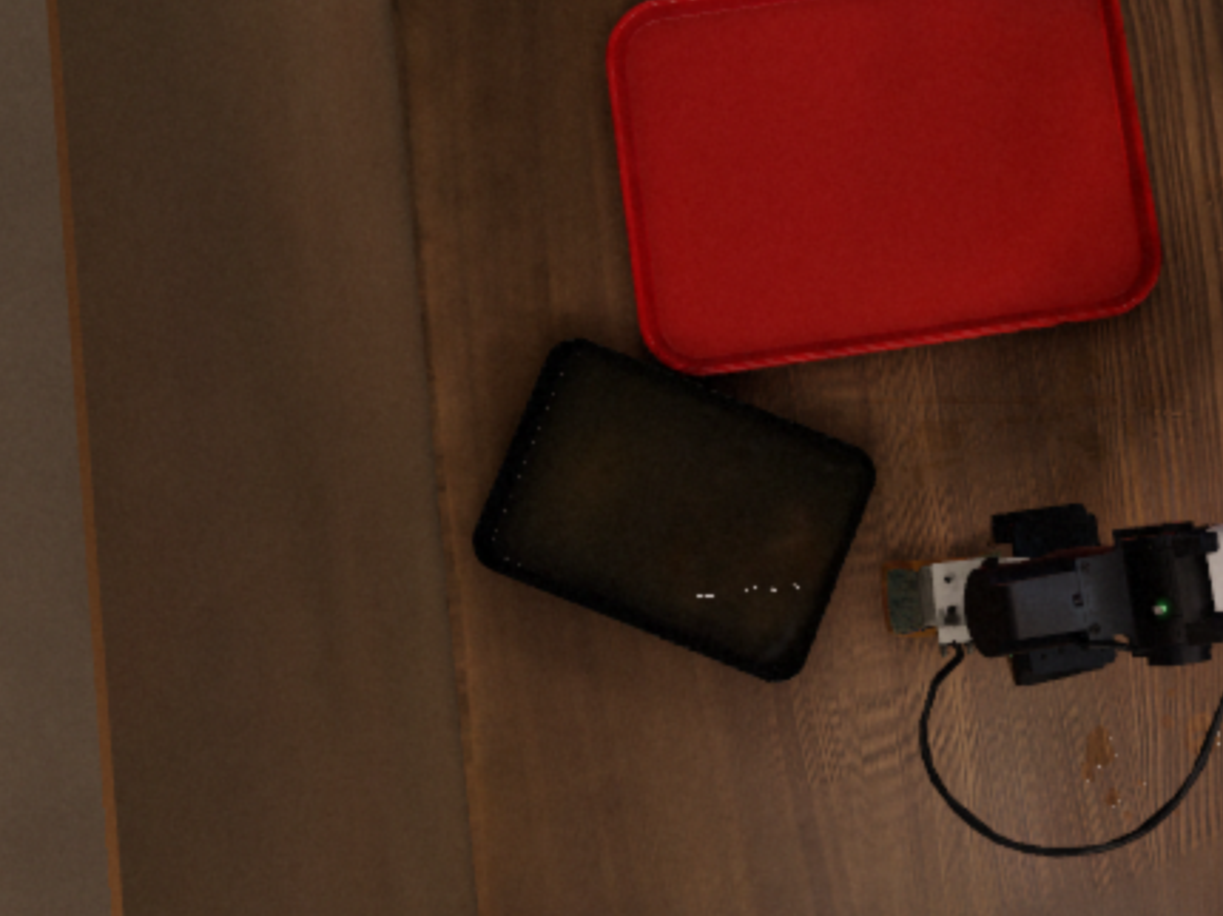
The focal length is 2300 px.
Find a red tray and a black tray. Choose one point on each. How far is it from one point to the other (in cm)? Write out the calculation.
Red tray: pixel (735, 135), depth ≈ 181.2 cm
Black tray: pixel (595, 530), depth ≈ 175.4 cm
Gap across the image ≈ 31.7 cm
Depth gap = 181.2 − 175.4 = 5.8 cm
Straight-line distance = √(gap across the image² + depth gap²) = √(31.7² + 5.8²) = 32.2 cm
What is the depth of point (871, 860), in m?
1.724
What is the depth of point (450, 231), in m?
1.800
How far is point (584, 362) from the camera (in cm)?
177.5
